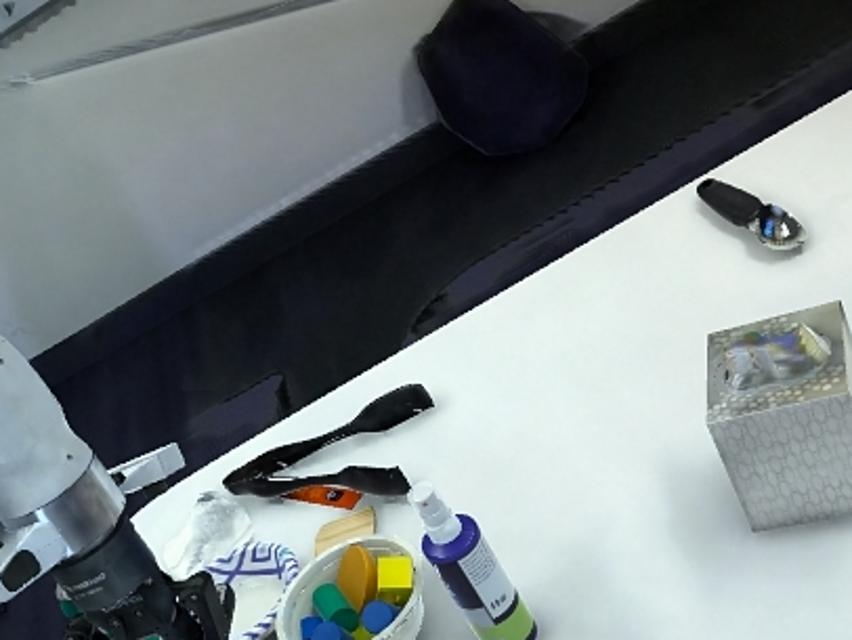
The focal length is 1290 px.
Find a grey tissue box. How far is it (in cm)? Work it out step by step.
Location: (790, 460)
Edge pixels: (766, 319), (818, 520)
Size in pixels = √((818 - 766)² + (520 - 319)²) = 208 px
Actual size ≈ 17.0 cm
Distance from the camera = focal length × actual size / size in pixels = 1290 × 17.0 / 208 = 105.4 cm
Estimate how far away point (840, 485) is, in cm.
102.4
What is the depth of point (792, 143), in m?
1.449
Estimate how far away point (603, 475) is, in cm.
122.7
